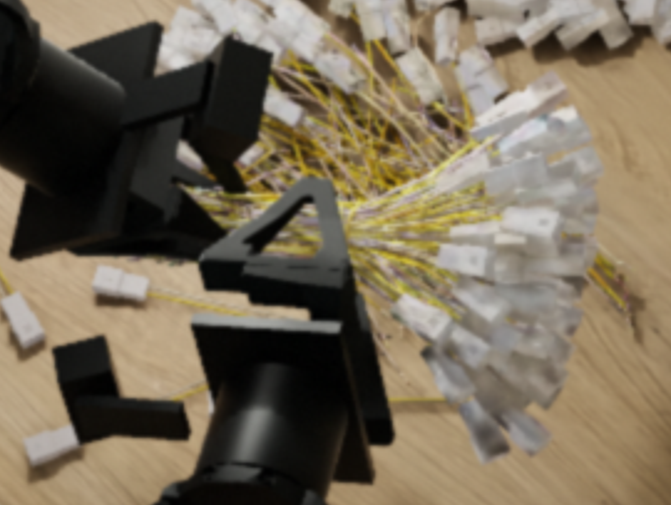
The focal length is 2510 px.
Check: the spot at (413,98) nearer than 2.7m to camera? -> yes
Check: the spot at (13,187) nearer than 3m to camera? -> yes
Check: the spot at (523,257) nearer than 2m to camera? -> yes
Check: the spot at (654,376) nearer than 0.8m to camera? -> no
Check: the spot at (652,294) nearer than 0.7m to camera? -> no
